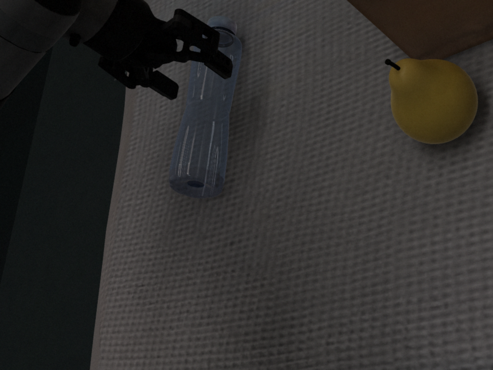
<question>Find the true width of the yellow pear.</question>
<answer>7.4 centimetres</answer>
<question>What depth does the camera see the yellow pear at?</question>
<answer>60.6 centimetres</answer>
